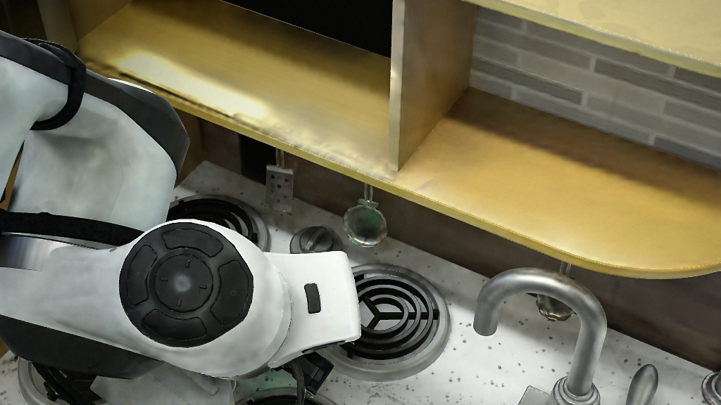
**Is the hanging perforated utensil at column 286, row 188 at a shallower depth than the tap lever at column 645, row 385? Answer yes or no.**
No.

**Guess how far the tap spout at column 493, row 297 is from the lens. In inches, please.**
I'd say 28.5in.

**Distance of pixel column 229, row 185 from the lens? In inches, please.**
Approximately 41.2in.

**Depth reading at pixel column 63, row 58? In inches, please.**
It's roughly 19.3in from the lens.

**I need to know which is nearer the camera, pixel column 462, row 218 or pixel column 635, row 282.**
Looks like pixel column 462, row 218.

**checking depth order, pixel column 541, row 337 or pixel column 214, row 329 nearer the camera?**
The nearer one is pixel column 214, row 329.

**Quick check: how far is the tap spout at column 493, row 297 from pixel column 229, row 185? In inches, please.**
The distance is about 16.3in.

